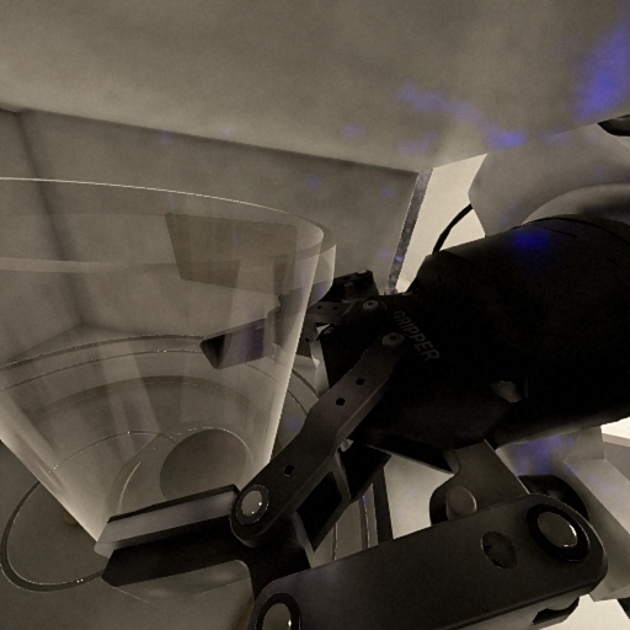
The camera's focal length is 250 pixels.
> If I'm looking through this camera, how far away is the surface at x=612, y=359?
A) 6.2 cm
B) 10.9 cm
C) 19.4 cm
A
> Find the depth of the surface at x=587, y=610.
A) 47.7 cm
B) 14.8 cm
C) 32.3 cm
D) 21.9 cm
B
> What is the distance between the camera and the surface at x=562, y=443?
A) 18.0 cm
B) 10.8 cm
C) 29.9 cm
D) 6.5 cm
B
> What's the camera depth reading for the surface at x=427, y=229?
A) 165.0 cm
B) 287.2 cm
A
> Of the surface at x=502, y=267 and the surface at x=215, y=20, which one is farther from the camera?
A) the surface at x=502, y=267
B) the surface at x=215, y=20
A
